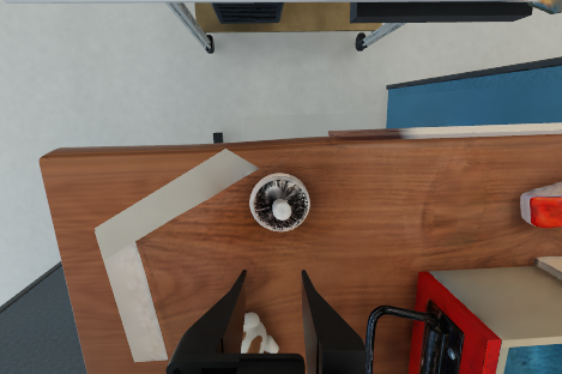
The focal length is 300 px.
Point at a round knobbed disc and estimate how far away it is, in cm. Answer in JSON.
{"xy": [277, 211], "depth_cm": 21.5}
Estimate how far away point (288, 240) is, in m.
0.260
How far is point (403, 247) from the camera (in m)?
0.270
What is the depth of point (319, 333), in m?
0.145
